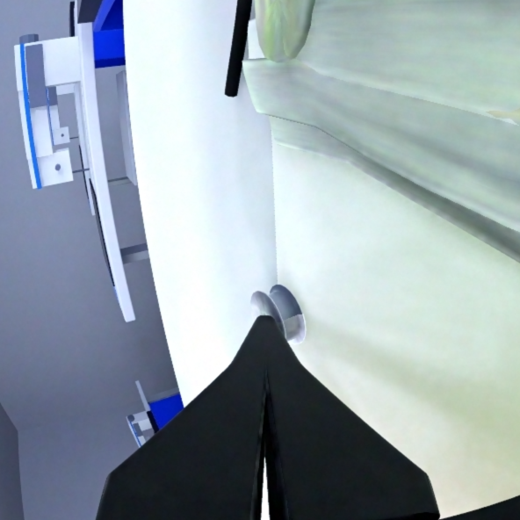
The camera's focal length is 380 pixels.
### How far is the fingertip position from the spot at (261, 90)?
I'd put it at 70 millimetres.

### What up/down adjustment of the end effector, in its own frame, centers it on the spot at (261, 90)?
It's 70 millimetres up in the gripper's frame.

